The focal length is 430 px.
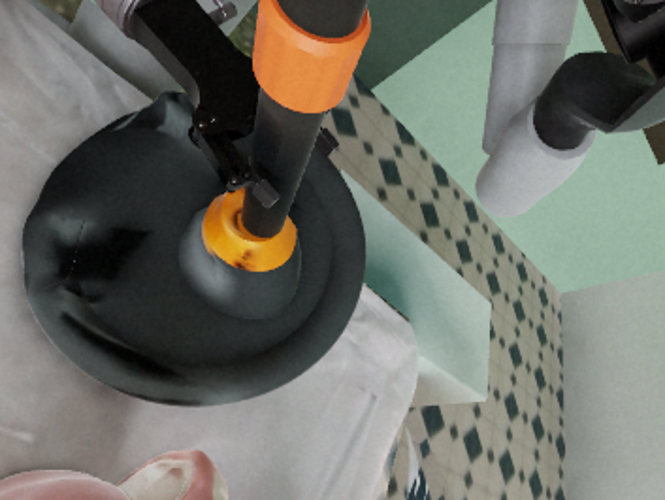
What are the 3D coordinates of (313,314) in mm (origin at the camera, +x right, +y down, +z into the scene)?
(-21, 82, 538)

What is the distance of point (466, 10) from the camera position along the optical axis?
1.719 metres

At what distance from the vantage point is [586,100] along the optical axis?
1.106 ft

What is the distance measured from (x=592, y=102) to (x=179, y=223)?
1.439ft

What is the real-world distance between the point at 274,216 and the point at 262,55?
0.182m

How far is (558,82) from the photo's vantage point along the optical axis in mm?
363

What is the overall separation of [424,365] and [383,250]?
1.158 ft

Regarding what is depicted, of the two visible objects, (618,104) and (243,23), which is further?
(243,23)

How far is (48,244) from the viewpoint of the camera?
0.500 metres

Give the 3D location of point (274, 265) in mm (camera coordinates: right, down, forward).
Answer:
(-62, 20, 493)

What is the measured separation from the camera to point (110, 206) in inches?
20.54

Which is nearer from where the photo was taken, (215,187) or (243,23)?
(215,187)

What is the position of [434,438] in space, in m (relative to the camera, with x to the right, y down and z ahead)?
(0.418, 0.770, 1.669)

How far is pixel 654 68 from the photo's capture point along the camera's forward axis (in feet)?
0.886

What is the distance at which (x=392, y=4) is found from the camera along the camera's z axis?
177.2 cm

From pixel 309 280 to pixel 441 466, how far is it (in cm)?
145.4

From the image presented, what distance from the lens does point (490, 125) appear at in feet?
1.802

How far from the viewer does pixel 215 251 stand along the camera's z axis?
0.485m

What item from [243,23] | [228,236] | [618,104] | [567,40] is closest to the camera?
[618,104]

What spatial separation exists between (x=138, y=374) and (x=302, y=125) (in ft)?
1.069

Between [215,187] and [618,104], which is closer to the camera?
[618,104]

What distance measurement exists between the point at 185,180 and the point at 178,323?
174mm

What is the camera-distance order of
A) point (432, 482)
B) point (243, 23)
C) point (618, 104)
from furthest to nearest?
point (243, 23) → point (432, 482) → point (618, 104)
